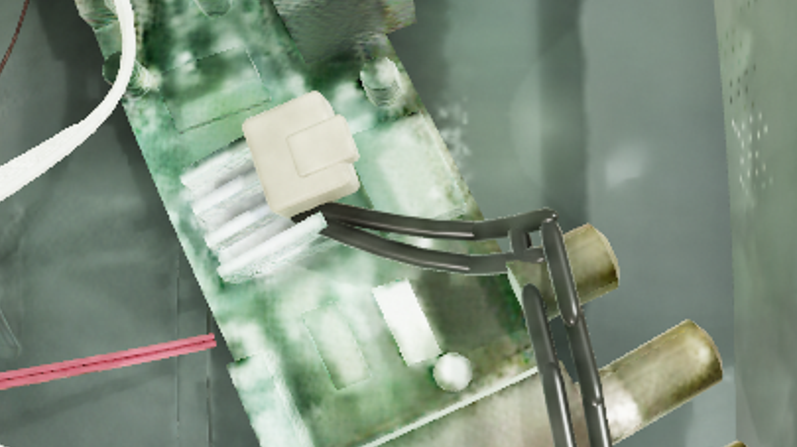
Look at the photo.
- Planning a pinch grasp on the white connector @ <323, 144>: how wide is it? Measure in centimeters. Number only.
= 1.3
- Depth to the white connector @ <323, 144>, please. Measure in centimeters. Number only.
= 10.3
